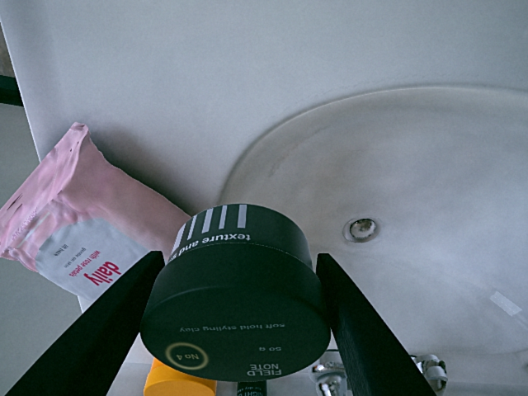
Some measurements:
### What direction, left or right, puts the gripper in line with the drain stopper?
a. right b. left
a

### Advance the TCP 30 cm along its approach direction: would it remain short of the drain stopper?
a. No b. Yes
a

